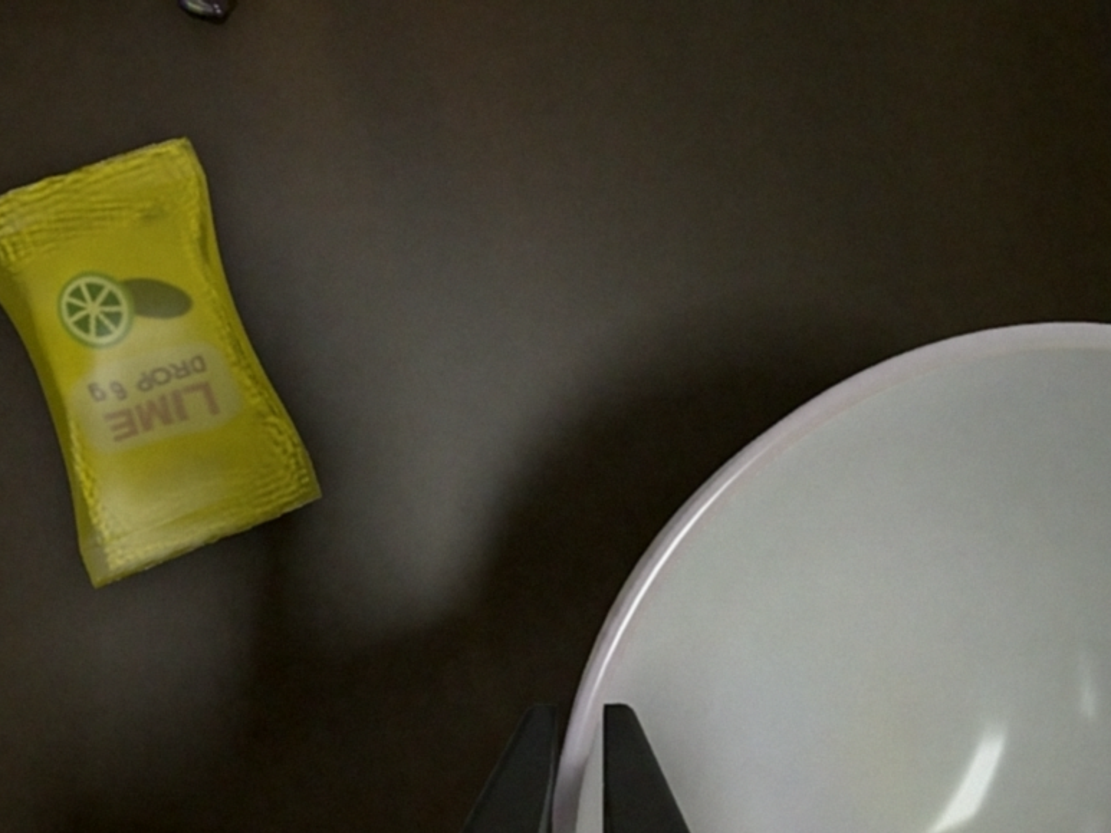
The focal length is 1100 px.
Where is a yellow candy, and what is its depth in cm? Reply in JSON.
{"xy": [128, 316], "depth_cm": 16.8}
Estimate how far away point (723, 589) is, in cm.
16.6
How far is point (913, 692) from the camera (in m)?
0.179
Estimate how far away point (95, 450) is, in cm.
17.0
